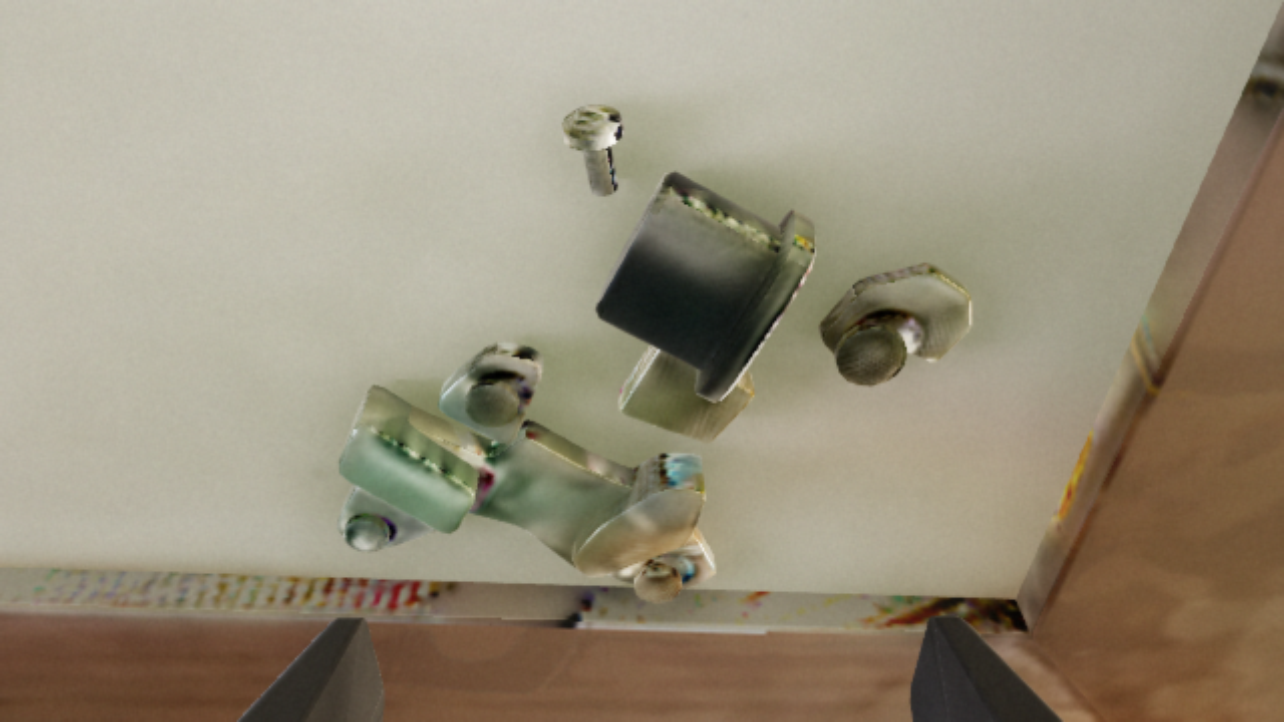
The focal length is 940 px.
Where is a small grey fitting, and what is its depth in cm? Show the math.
Pixel: (885, 319)
Edge pixels: (828, 349), (967, 290)
Apparent span = sqrt((967 - 828)^2 + (349 - 290)^2) = 151 px
Actual span ≈ 1.7 cm
Distance = focal length * actual span / apparent span = 940 * 1.7 / 151 = 10.6 cm
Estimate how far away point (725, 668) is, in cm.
13.7
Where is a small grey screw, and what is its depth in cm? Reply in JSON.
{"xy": [586, 127], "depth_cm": 9.2}
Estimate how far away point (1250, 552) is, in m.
0.12
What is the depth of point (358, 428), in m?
0.11
